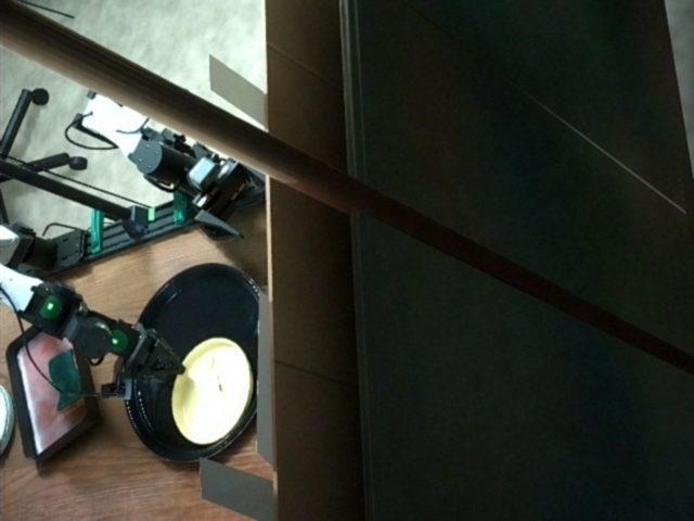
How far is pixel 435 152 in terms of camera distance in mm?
1622

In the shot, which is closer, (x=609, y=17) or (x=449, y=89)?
(x=449, y=89)

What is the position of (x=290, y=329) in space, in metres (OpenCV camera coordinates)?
(-0.061, 0.074, 1.304)

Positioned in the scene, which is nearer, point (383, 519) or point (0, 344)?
point (383, 519)

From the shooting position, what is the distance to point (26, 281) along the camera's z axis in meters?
2.053

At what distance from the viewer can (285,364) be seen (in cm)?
128.3

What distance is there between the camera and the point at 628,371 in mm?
1969

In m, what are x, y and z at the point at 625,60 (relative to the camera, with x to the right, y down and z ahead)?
(0.538, -0.387, 2.346)

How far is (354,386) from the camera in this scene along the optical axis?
1.375 metres

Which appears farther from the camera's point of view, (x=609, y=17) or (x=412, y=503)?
(x=609, y=17)

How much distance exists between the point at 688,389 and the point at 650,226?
0.993 feet

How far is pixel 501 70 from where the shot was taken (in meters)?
1.864

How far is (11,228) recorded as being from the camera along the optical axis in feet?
7.800

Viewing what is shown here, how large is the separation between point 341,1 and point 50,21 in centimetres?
54.2

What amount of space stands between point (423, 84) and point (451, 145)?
0.094m

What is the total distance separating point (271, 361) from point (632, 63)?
1371mm

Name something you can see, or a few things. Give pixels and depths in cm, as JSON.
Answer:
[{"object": "yellow dirty plate", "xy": [213, 399], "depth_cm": 213.2}]

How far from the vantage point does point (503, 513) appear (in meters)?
1.527
